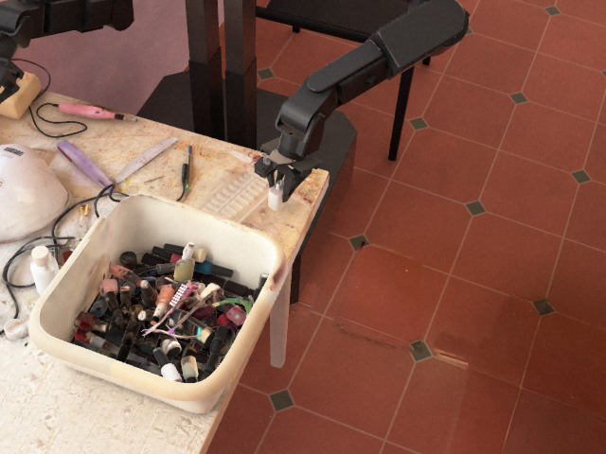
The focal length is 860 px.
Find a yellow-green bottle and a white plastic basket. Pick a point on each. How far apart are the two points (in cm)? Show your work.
Yellow-green bottle: at (187, 262), depth ≈ 150.1 cm
White plastic basket: at (49, 320), depth ≈ 136.9 cm
Gap in the image plane ≈ 21.1 cm
Depth gap = 150.1 - 136.9 = 13.2 cm
Total distance = √(gap in the image plane² + depth gap²) = √(21.1² + 13.2²) = 24.9 cm
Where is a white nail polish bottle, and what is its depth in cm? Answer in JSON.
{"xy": [172, 375], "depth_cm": 138.6}
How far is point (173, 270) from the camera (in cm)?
153.7
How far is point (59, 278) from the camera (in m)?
1.375
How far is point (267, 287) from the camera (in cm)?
140.5
